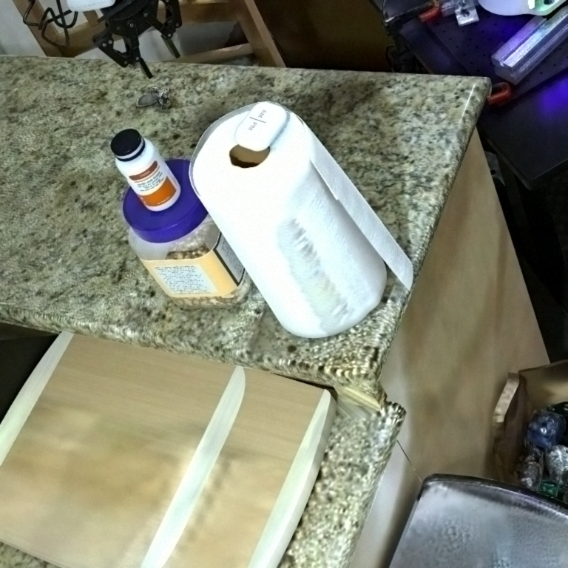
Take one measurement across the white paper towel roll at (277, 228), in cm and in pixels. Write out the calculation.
Actual span ≈ 15.5 cm
Edge pixels: (236, 255), (350, 181)
Span in pixels = √((350 − 236)² + (255 − 181)²) = 136 px
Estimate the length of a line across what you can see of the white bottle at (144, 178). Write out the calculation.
Actual span ≈ 5.0 cm
Edge pixels: (131, 187), (166, 164)
Span in pixels = √((166 − 131)² + (187 − 164)²) = 42 px
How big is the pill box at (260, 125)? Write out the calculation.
Actual span ≈ 5.9 cm
Edge pixels: (244, 147), (277, 105)
Span in pixels = √((277 − 244)² + (147 − 105)²) = 53 px
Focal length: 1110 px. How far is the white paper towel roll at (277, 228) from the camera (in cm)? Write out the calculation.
Depth = focal length × actual span ÷ span in pixels = 1110 × 15.5 ÷ 136 = 126.5 cm
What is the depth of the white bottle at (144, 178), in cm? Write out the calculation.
Depth = focal length × actual span ÷ span in pixels = 1110 × 5.0 ÷ 42 = 132.1 cm
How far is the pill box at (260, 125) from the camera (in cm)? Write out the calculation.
Depth = focal length × actual span ÷ span in pixels = 1110 × 5.9 ÷ 53 = 123.6 cm
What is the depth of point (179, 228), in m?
1.346
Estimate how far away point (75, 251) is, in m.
1.627
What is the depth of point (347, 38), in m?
2.892
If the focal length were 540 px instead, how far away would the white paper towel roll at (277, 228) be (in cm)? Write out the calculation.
Depth = focal length × actual span ÷ span in pixels = 540 × 15.5 ÷ 136 = 61.5 cm
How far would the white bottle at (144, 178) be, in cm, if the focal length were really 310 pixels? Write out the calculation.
Depth = focal length × actual span ÷ span in pixels = 310 × 5.0 ÷ 42 = 36.9 cm
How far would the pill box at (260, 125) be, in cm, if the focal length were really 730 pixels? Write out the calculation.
Depth = focal length × actual span ÷ span in pixels = 730 × 5.9 ÷ 53 = 81.3 cm
